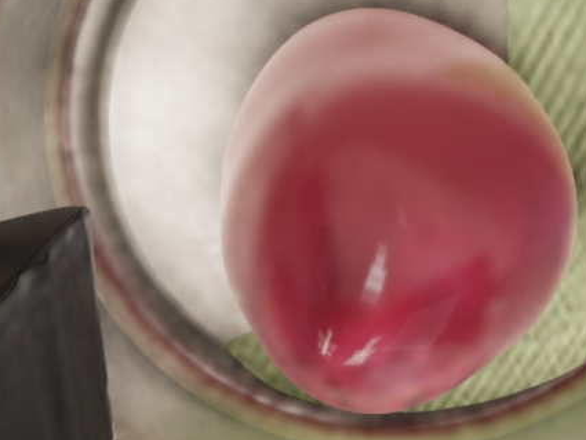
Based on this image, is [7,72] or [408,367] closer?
[408,367]

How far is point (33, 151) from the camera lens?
9.4 centimetres

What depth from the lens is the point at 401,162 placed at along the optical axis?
0.206ft

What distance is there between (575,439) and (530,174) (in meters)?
0.049

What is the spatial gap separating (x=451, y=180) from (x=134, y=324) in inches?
2.40

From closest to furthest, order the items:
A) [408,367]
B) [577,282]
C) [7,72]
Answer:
1. [408,367]
2. [7,72]
3. [577,282]

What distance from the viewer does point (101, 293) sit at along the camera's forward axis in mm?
106

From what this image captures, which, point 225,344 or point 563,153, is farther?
point 225,344

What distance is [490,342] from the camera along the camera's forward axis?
67mm

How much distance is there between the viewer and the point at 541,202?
2.75 inches

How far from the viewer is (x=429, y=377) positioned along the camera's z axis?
0.064 metres

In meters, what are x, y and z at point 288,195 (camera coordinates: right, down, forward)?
(0.000, -0.002, 0.063)

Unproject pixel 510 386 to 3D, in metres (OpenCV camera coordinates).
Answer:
(0.033, 0.025, 0.111)

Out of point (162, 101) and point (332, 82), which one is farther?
point (162, 101)

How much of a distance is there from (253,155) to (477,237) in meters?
0.023

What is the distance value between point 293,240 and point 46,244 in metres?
0.019

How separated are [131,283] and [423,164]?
0.059 metres

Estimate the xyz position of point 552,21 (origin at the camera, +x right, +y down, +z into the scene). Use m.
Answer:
(0.032, -0.025, 0.093)

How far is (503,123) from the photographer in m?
0.071

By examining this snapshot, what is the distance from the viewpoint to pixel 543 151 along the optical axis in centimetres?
7.3

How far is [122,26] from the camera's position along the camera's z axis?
98 millimetres

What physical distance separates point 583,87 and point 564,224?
1.18 inches

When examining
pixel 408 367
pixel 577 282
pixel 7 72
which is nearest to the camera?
pixel 408 367
